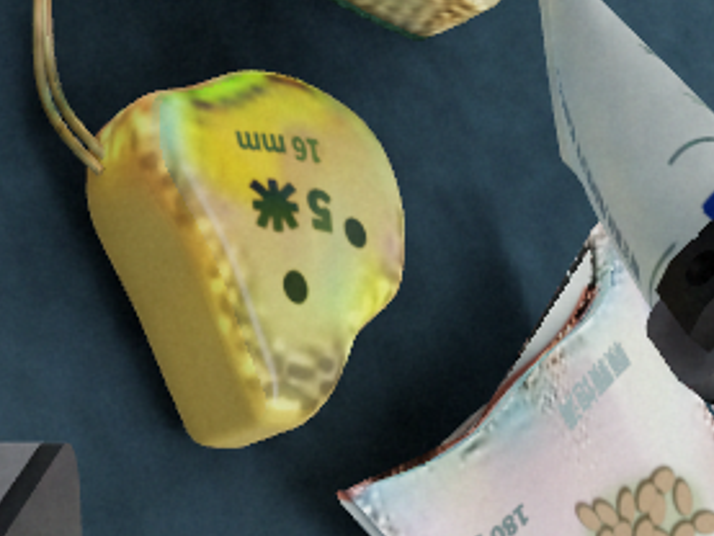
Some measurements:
- Can you estimate how far the point at (x=545, y=529) is from the yellow tape measure at (x=308, y=202) (metres)?
= 0.10
- checking depth order, the point at (x=488, y=42) or the yellow tape measure at (x=308, y=202) nearer the camera?
= yellow tape measure at (x=308, y=202)
- Could you figure out which of the point at (x=663, y=135) and the point at (x=132, y=34) is farther away?
= point at (x=132, y=34)
